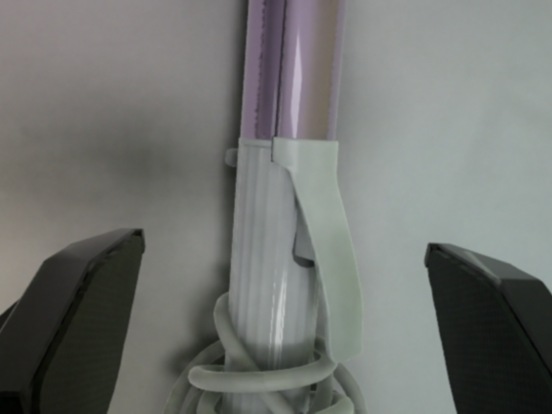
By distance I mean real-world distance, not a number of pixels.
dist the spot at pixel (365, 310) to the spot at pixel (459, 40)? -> 0.105 m.
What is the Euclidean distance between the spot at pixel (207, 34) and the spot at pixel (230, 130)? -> 0.032 m.
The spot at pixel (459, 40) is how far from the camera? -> 0.185 m.
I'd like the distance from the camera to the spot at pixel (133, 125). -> 0.167 m.
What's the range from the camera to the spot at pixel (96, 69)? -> 0.162 m.
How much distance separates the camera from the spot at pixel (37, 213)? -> 0.166 m.
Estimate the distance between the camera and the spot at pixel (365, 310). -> 0.198 m.
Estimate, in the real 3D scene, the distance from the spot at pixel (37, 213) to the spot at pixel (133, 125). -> 0.043 m.
